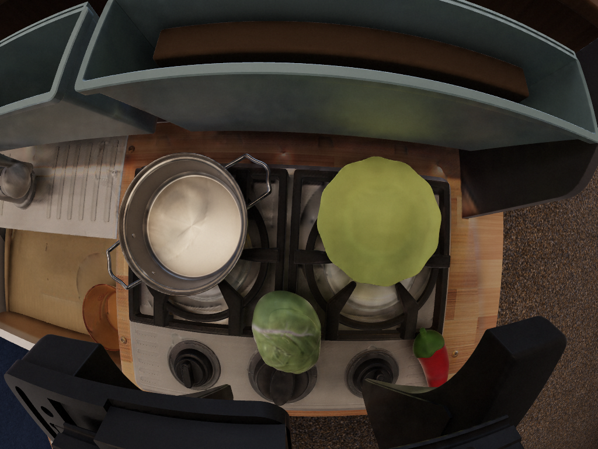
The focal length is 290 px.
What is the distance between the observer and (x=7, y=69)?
109 mm

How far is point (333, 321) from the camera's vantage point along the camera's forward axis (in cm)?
21.5

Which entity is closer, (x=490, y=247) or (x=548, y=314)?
(x=490, y=247)

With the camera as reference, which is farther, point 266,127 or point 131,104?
point 266,127

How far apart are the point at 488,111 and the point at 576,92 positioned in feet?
0.242

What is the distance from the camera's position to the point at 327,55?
0.117 meters

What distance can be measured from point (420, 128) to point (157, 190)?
0.643 feet

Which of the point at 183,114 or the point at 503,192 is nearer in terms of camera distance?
the point at 183,114

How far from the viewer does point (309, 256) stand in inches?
8.55

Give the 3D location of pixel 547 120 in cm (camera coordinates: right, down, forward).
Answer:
(10.7, -4.4, 8.9)

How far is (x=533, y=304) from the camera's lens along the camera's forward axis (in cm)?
78.2

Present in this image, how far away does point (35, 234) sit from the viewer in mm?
341

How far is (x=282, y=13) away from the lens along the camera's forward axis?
112 mm

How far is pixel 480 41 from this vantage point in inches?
4.34

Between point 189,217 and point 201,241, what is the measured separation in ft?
0.068

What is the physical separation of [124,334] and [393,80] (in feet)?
0.978

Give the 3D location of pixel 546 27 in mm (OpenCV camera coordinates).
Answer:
(286, -227, 198)
